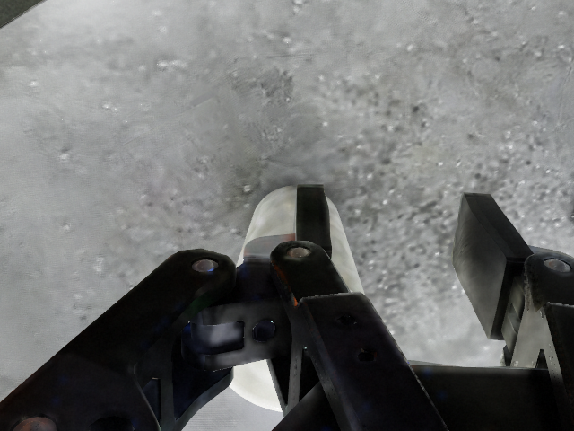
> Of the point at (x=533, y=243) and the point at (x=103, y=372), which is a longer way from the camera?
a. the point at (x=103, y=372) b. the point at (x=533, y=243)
b
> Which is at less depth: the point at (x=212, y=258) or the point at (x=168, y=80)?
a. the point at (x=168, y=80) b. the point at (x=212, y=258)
b
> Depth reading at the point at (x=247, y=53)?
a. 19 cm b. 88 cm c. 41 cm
c
